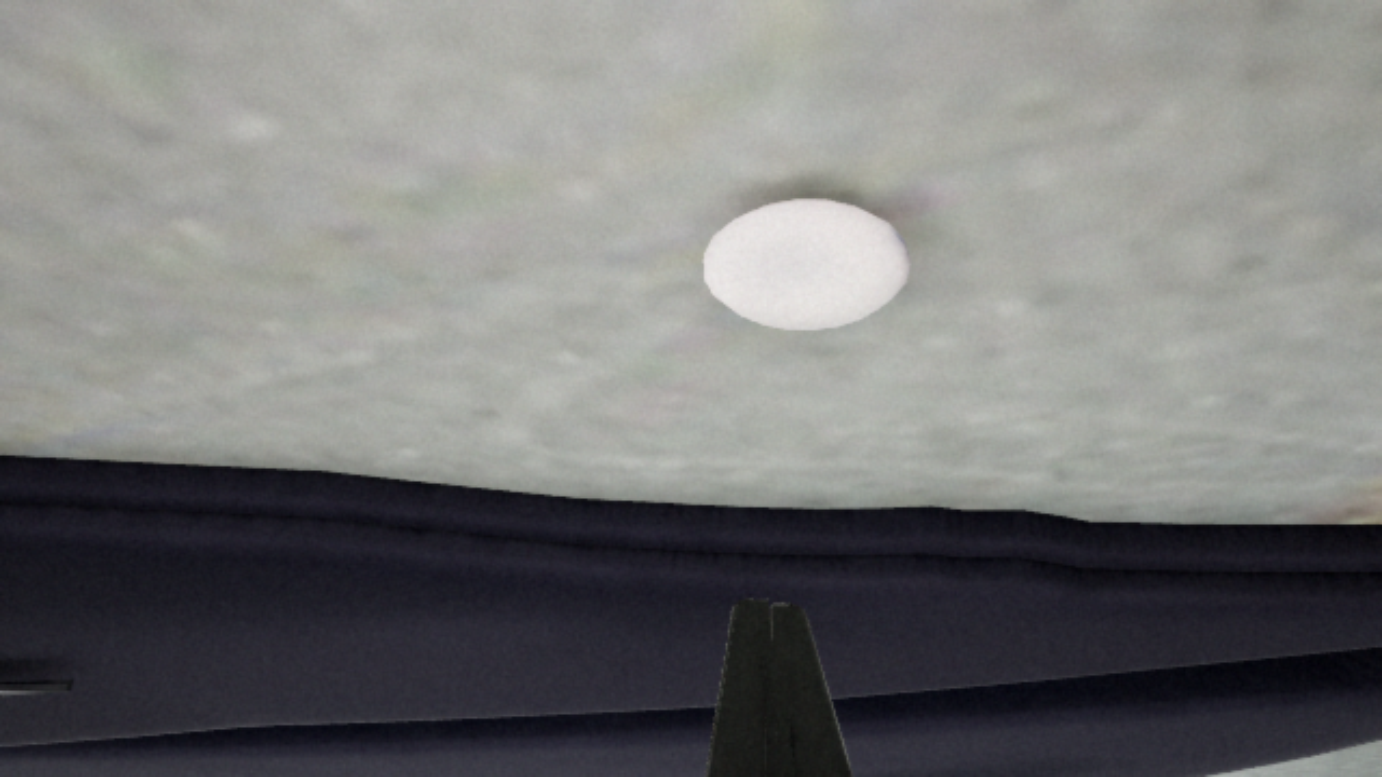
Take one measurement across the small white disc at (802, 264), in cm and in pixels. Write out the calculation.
Real size ≈ 2.1 cm
Edges: (703, 264), (910, 264)
Size in the image = 910 − 703 = 207 px
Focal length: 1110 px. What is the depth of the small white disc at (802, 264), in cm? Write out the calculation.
Depth = focal length × real size ÷ size in the image = 1110 × 2.1 ÷ 207 = 11.3 cm
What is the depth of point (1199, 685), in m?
0.223
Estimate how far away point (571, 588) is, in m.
0.176
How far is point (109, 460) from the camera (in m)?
0.170
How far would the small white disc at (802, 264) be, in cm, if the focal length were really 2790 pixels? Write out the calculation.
Depth = focal length × real size ÷ size in the image = 2790 × 2.1 ÷ 207 = 28.3 cm
